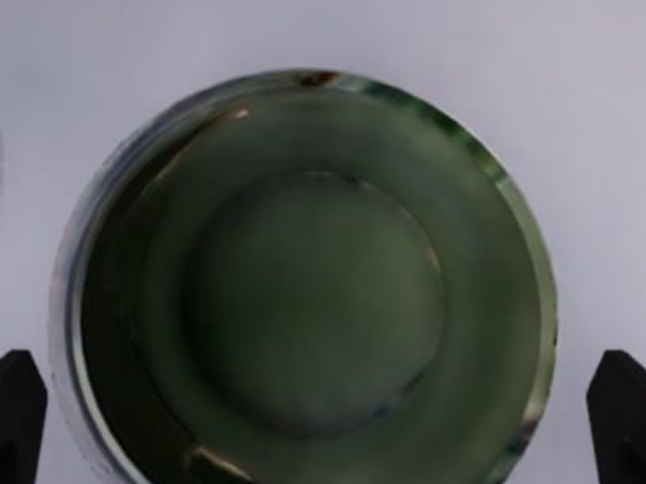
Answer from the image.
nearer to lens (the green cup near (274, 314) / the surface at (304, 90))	the surface at (304, 90)
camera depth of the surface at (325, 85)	0.105 metres
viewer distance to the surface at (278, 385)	0.178 metres
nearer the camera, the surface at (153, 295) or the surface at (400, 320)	the surface at (153, 295)
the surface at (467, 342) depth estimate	0.148 metres
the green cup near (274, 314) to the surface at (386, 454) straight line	0.050 metres
